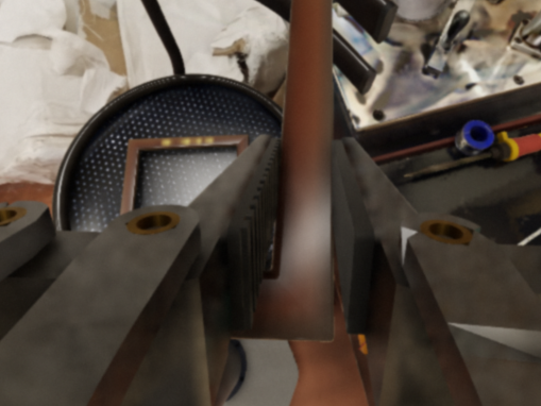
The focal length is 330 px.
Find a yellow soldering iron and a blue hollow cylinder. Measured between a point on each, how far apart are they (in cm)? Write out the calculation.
Yellow soldering iron: pixel (512, 148), depth ≈ 30.7 cm
Blue hollow cylinder: pixel (482, 129), depth ≈ 31.7 cm
Gap in the image plane ≈ 3.0 cm
Depth gap = 31.7 - 30.7 = 1.0 cm
Straight-line distance = sqrt(gap in the image plane^2 + depth gap^2) = sqrt(3.0^2 + 1.0^2) = 3.2 cm
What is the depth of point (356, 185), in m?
0.07
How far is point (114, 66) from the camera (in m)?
0.95
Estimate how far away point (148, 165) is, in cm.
49.9
